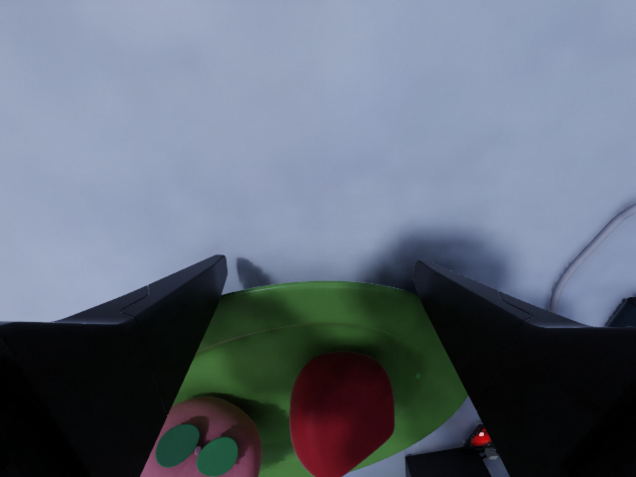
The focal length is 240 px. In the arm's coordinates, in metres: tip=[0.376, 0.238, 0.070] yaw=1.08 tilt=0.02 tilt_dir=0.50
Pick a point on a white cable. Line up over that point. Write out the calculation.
White cable: at (631, 212)
Spot straight below the gripper: (321, 258)
Error right in the image ≈ 0.145 m
Error up in the image ≈ 0.031 m
Image right, in the arm's axes = (cos(yaw), sin(yaw)) = (cos(1.08), sin(1.08)) = (0.471, 0.882)
Image up, in the arm's axes = (-sin(yaw), cos(yaw)) = (-0.882, 0.471)
Move = error right × image right + error up × image up = 0.145 × (0.471, 0.882) + 0.031 × (-0.882, 0.471) = (0.041, 0.142) m
Target = tip + move = (0.376, 0.238) + (0.041, 0.142) = (0.417, 0.380) m
Length of the move = √(0.041² + 0.142²) = 0.148 m
Lined up to begin with (within 0.02 m)? 0.148 ≥ 0.02, so no
